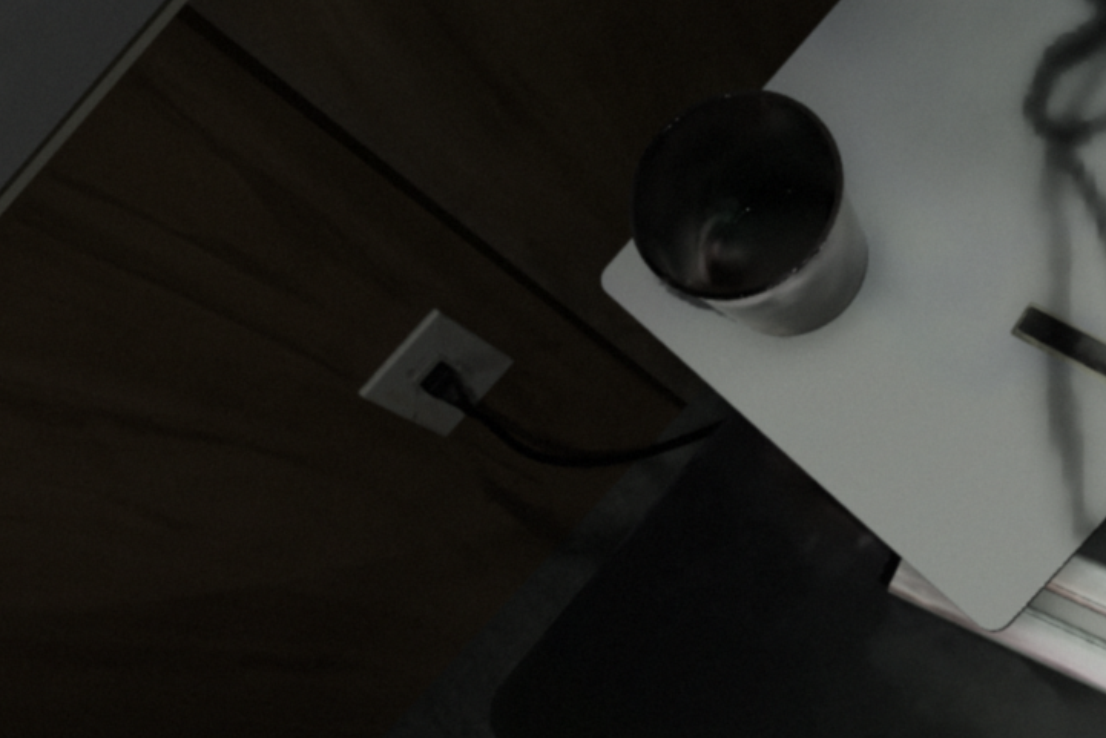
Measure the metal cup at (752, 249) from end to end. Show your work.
True size ≈ 8.7 cm
Edge pixels: (705, 98), (780, 335)
Size in pixels = √((780 − 705)² + (335 − 98)²) = 249 px
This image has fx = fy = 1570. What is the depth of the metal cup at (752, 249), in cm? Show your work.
Distance from the camera = focal length × true size ÷ size in pixels = 1570 × 8.7 ÷ 249 = 54.9 cm
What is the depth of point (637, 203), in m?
0.52
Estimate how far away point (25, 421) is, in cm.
89.4
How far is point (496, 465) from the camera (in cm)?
136.5
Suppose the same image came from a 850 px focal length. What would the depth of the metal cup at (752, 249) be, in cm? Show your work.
Distance from the camera = focal length × true size ÷ size in pixels = 850 × 8.7 ÷ 249 = 29.7 cm
